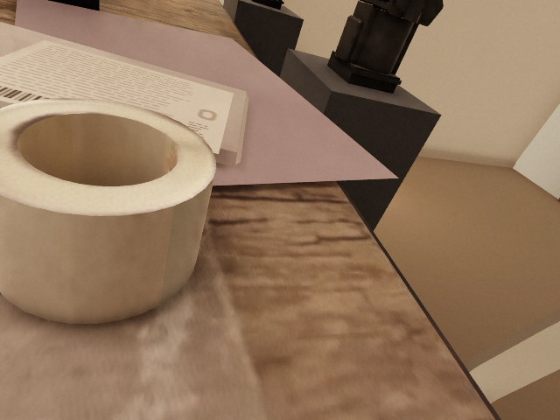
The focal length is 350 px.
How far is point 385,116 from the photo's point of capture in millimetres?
361

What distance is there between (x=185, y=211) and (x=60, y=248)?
0.02 metres

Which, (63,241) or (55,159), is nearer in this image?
(63,241)

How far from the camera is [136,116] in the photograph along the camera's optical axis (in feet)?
0.32

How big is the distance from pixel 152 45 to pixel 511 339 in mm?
396

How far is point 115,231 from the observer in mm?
67

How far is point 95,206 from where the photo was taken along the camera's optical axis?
0.07 metres

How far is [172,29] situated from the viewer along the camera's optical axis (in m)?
0.31

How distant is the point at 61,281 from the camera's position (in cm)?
7.2

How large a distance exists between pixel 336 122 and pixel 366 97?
38 millimetres

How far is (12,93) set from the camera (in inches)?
5.27

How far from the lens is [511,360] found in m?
0.32

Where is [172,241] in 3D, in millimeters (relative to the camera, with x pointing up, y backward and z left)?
(-7, -79, 24)

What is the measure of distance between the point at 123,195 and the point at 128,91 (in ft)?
0.38

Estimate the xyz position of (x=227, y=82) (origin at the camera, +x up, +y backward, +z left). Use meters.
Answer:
(0.088, -0.240, 0.036)

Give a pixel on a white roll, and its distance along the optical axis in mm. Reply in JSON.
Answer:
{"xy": [76, 220], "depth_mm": 63}

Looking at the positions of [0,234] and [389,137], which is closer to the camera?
[0,234]

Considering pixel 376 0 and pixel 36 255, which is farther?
pixel 376 0
